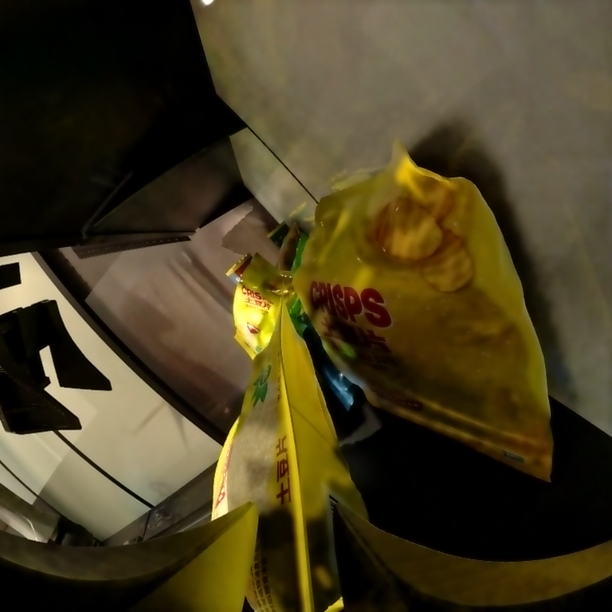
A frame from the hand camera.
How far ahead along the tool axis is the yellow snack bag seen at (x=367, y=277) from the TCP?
~3.0 in

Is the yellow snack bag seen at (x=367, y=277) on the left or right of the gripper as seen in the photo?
Right

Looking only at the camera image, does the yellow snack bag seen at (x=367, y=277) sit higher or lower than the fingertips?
Higher

